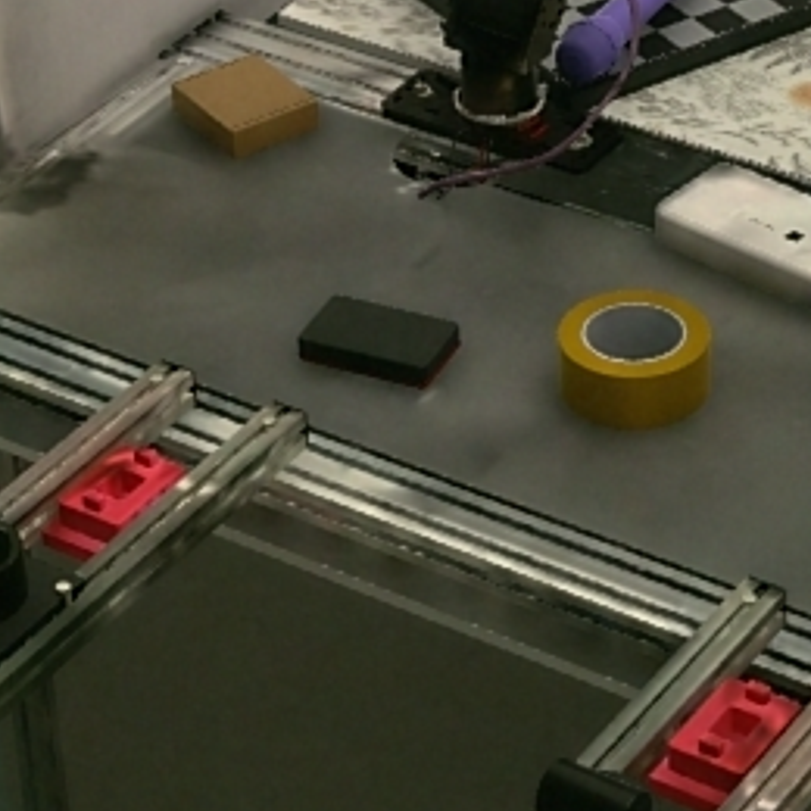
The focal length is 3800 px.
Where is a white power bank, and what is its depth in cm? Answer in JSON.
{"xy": [768, 257], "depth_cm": 288.6}
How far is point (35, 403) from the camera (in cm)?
287.5
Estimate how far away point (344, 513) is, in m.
2.719
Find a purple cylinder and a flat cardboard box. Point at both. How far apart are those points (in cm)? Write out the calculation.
Purple cylinder: at (584, 54), depth ≈ 309.3 cm
Flat cardboard box: at (229, 120), depth ≈ 310.2 cm
Offset in the image plane ≈ 29.5 cm
Depth offset = 310.2 - 309.3 = 0.9 cm
Total distance = √(offset in the image plane² + depth offset²) = √(29.5² + 0.9²) = 29.5 cm
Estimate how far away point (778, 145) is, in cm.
307.0
